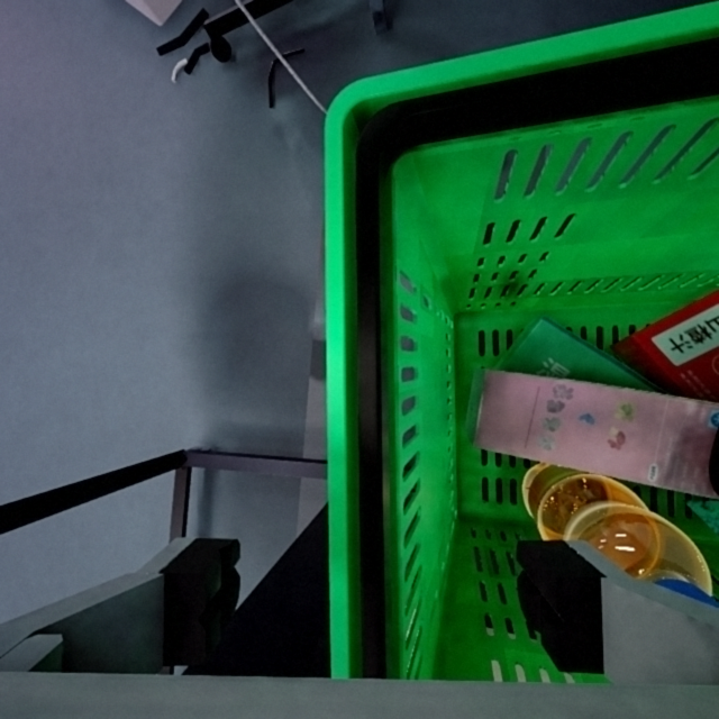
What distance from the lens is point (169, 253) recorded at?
1219 mm

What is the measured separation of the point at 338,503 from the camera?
103mm

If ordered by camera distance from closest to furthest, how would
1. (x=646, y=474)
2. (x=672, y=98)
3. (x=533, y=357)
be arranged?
1. (x=672, y=98)
2. (x=646, y=474)
3. (x=533, y=357)

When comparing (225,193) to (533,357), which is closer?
(533,357)

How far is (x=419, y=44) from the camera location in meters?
1.026

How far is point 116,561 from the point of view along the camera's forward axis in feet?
4.031

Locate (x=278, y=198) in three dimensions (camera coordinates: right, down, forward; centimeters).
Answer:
(-27.6, -54.7, 112.2)

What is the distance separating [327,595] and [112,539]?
1133 mm

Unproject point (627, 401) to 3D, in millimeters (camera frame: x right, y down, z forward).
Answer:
(150, 24, 185)

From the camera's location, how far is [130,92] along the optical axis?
1.286 metres

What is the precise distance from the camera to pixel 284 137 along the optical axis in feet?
3.688

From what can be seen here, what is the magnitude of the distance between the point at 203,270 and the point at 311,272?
412 mm

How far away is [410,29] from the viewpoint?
3.394ft

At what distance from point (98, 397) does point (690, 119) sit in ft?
5.338

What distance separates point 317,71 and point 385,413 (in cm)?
140.3

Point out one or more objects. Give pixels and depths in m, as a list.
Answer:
- green basket [397,172]: 0.123 m
- long pink box [642,433]: 0.184 m

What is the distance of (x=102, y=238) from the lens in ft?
4.247

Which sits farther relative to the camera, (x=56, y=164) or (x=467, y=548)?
(x=56, y=164)
